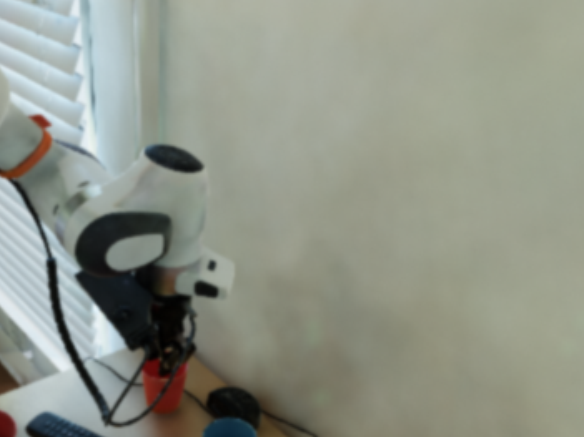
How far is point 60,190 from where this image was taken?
0.656 metres

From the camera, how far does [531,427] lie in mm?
627

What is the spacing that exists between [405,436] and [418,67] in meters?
0.473

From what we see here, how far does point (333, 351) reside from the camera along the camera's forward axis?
0.837 meters

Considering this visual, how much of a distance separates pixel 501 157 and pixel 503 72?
3.15 inches

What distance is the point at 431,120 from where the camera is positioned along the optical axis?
65.5cm

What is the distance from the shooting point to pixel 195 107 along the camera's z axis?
0.955m

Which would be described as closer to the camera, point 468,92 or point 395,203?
point 468,92

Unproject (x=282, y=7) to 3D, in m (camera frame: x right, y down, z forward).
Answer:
(-0.011, -0.257, 0.783)

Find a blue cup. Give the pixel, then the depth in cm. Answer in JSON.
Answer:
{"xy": [220, 436], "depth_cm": 83.7}

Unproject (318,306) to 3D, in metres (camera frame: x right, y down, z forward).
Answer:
(0.040, 0.133, 0.842)

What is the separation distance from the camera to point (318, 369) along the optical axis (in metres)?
0.869

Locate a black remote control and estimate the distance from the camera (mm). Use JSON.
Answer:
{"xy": [57, 427], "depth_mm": 846}

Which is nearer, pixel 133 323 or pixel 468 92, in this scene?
pixel 468 92

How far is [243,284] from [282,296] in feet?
0.302

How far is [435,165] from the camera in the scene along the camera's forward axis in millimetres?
661

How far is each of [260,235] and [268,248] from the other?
0.082ft

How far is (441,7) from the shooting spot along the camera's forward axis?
62.6 cm
